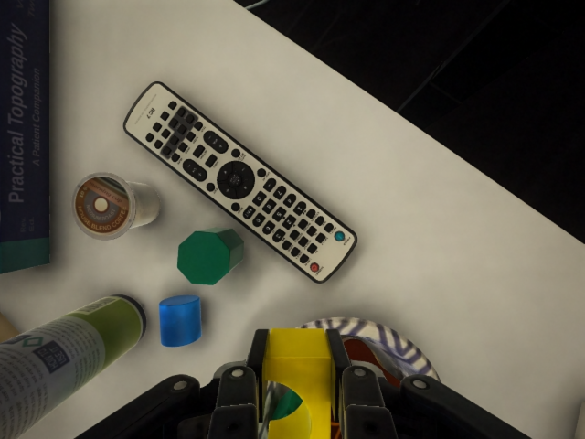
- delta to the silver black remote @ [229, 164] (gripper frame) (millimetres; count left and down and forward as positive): (51, -105, 75)
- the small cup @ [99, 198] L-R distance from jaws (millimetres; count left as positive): 139
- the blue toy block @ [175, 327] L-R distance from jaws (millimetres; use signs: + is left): 93
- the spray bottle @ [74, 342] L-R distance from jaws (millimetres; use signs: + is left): 141
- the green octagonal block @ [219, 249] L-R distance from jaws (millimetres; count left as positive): 55
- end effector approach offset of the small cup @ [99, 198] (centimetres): 5.6
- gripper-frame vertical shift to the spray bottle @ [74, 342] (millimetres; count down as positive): 14
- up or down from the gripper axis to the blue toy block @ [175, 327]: down
